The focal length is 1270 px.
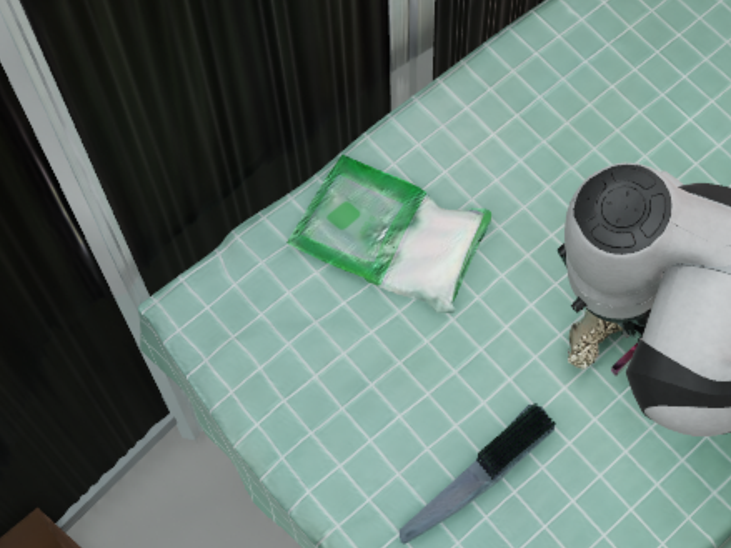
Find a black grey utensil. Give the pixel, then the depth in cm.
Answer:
(467, 492), 130.0 cm

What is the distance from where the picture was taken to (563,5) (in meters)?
1.554

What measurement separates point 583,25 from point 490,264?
340mm

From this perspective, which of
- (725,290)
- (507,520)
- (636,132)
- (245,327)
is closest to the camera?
(725,290)

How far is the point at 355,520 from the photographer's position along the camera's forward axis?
130.3cm

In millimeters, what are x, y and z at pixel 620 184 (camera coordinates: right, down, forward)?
(183, -65, 907)

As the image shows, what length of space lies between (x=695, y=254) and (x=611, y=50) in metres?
0.678

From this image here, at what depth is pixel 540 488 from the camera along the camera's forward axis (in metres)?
1.309

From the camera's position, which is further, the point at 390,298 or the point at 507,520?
the point at 390,298

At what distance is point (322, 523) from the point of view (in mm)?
1302

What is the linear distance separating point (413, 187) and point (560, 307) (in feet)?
0.705

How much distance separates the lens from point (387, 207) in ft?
4.736

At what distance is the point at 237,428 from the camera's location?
1347 mm

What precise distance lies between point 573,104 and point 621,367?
0.383 m

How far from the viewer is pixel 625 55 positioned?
1.526 meters

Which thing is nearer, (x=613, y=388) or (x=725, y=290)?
(x=725, y=290)

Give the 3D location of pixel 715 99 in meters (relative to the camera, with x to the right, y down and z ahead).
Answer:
(0.417, -0.210, 1.499)

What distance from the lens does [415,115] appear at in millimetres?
1496
